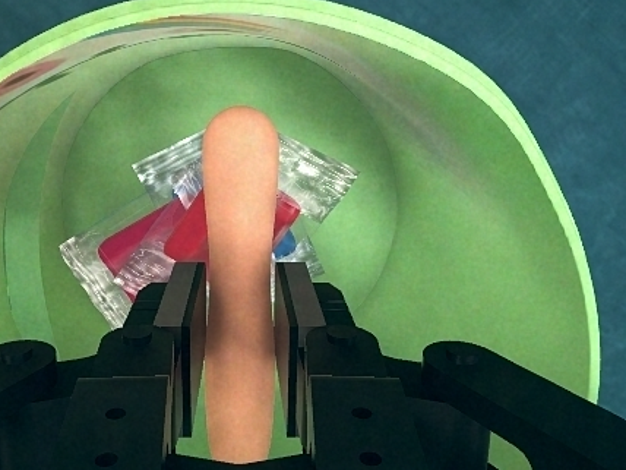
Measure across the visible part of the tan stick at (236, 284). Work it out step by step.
Actual size: about 1.3 cm
Endpoints: (209, 284), (270, 284)
Size in the image = 270 - 209 = 61 px
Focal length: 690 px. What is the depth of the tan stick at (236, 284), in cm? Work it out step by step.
Distance from the camera = focal length * actual size / size in the image = 690 * 1.3 / 61 = 14.7 cm
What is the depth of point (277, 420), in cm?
21.9
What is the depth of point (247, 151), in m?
0.141
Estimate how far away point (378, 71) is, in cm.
14.7
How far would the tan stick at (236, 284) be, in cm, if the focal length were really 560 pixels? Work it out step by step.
Distance from the camera = focal length * actual size / size in the image = 560 * 1.3 / 61 = 11.9 cm
